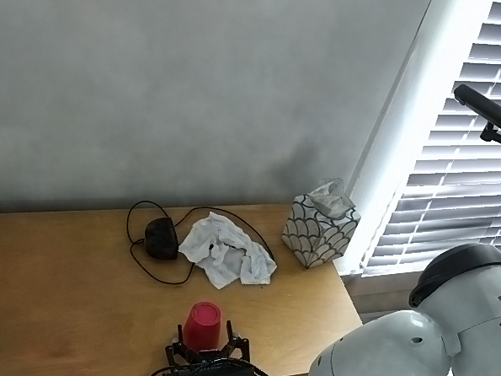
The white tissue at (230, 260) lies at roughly 1.25 metres from the camera.
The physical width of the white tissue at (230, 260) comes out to 0.19 metres.
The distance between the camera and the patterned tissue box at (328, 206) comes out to 1.23 metres.
